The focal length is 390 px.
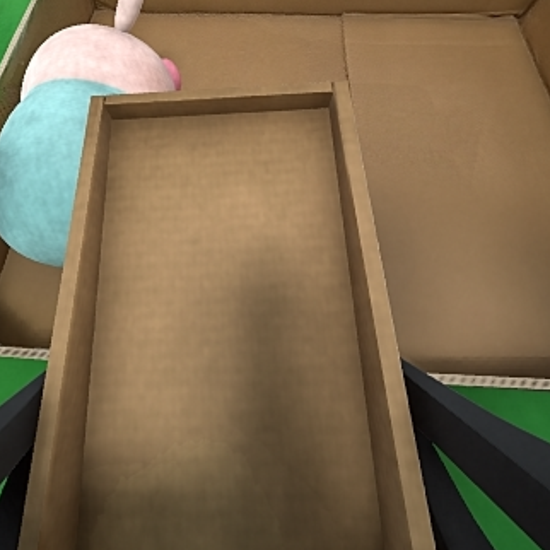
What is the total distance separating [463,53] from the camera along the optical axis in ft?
1.153

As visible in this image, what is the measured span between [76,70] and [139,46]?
51 millimetres

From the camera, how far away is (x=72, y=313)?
0.090 meters

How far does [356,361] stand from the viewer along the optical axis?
0.107 meters

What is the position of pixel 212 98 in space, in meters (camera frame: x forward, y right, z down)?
(0.103, -0.018, -0.053)

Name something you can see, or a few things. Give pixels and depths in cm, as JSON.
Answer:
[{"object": "long brown cardboard box", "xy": [238, 426], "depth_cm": 10.4}]

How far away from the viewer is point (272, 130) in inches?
4.38

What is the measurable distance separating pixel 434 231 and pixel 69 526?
0.275 meters

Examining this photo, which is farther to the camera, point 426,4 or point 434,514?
point 426,4

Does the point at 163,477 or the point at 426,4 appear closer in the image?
the point at 163,477

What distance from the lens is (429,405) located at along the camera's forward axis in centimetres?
9.0

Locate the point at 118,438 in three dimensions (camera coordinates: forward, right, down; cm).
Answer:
(10.1, -3.9, 3.7)

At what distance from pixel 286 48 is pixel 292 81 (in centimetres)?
4.3

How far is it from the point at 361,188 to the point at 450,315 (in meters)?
0.209

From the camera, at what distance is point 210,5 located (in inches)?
13.28

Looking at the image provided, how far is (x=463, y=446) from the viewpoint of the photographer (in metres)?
0.082

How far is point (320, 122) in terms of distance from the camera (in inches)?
4.43
